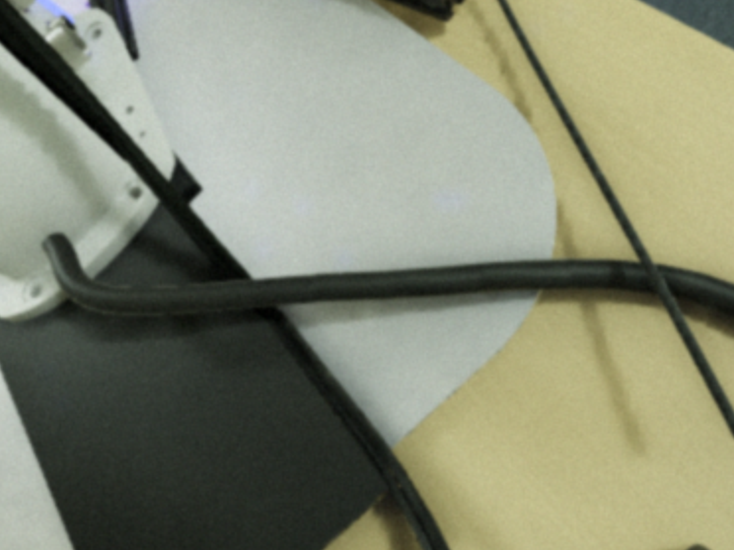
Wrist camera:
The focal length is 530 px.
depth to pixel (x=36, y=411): 27.9 centimetres
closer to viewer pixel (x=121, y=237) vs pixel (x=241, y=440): pixel (x=241, y=440)
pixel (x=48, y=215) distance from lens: 26.5 centimetres
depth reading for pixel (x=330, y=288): 23.1 centimetres
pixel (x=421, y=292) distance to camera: 23.0 centimetres
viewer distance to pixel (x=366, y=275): 23.2 centimetres
